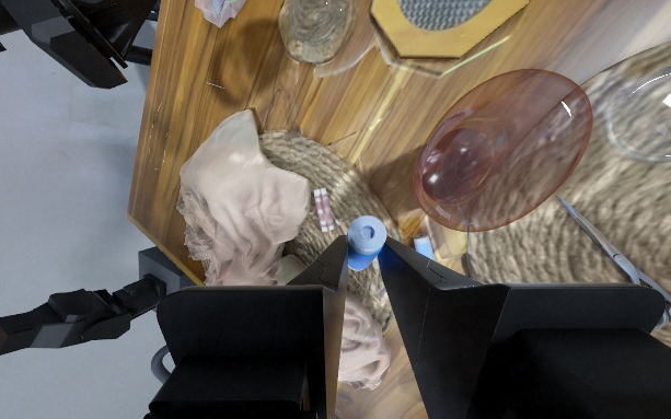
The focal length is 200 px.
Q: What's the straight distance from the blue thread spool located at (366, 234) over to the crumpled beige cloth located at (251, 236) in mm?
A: 220 mm
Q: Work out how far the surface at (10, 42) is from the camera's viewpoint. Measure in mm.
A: 353 mm
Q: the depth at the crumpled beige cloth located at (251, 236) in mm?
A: 270 mm
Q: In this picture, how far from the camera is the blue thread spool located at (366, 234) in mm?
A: 89 mm
